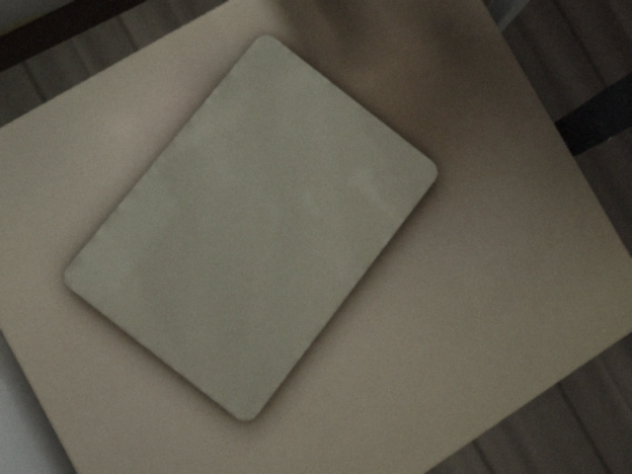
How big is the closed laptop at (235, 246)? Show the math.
Real span ≈ 31.9 cm
Edges: (153, 353), (351, 98)
Apparent span = √((351 − 153)² + (353 − 98)²) = 323 px
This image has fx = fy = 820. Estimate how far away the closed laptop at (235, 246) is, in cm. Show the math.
Distance from the camera = focal length × real span / apparent span = 820 × 31.9 / 323 = 81.0 cm
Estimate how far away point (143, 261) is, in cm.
79.1
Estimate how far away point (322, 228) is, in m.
0.81
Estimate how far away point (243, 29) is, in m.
0.85
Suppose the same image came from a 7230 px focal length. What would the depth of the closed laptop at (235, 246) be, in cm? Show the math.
Distance from the camera = focal length × real span / apparent span = 7230 × 31.9 / 323 = 714.0 cm
